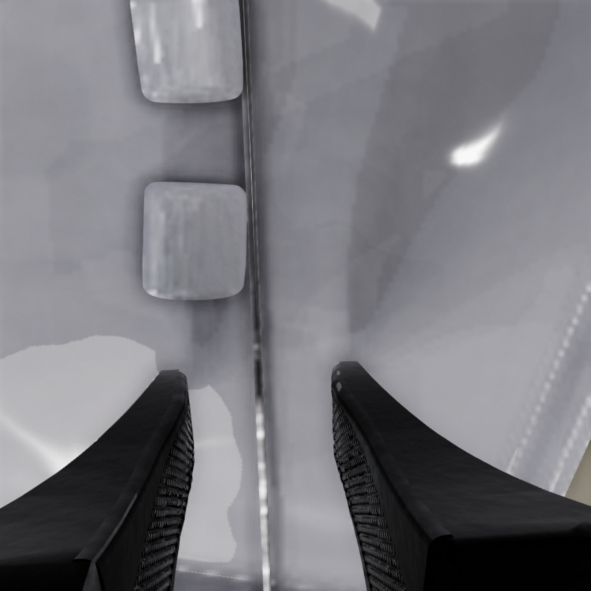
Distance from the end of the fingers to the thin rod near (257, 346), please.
1.3 centimetres.
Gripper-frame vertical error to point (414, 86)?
Up 6.6 centimetres.
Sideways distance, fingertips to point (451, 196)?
Right 4.8 centimetres.
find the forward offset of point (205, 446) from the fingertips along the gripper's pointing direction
1.4 centimetres.
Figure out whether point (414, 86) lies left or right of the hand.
Right.
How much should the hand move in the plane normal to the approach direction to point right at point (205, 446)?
Left 1.6 centimetres; down 2.4 centimetres.
